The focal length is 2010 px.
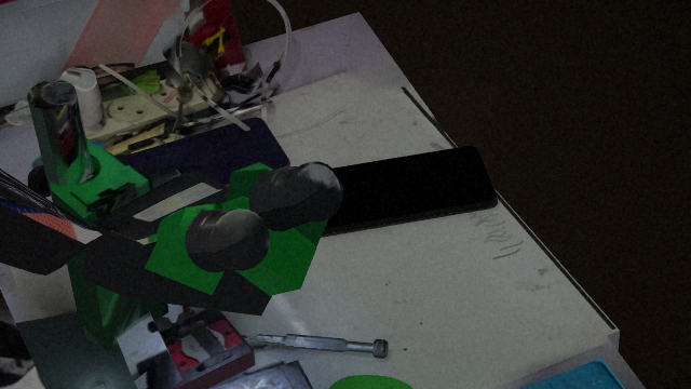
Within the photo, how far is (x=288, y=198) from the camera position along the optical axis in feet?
4.139

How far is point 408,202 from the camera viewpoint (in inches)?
67.21

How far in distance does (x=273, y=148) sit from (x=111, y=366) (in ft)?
0.913

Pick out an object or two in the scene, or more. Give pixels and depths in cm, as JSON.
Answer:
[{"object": "white cable", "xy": [288, 26], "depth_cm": 180.6}, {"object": "black smartphone", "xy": [406, 195], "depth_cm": 171.4}, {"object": "silver screwdriver", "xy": [362, 347], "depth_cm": 158.6}]

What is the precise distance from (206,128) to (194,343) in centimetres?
27.5

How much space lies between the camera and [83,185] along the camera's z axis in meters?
1.483

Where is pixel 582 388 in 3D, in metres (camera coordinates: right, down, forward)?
(0.183, 0.150, 1.554)

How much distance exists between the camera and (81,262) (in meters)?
1.505

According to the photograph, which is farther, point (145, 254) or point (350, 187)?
point (350, 187)

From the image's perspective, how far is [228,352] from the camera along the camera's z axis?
1.574 metres

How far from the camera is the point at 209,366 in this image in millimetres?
1564

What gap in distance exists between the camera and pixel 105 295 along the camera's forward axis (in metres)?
1.515

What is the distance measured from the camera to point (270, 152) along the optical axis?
69.17 inches

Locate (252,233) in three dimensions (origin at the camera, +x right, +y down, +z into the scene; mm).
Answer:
(-58, 24, 1241)

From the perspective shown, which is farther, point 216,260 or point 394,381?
point 394,381

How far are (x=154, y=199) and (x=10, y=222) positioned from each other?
0.397 ft

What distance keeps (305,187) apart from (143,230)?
0.447 ft

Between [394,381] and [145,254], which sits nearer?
[145,254]
